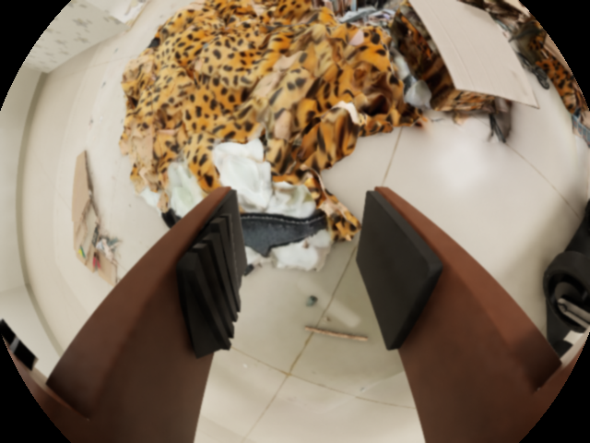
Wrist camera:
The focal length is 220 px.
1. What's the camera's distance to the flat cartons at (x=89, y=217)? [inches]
The depth is 18.5 inches.
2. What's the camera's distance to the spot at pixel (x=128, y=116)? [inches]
The depth is 10.1 inches.
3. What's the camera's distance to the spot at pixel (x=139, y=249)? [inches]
The depth is 17.2 inches.
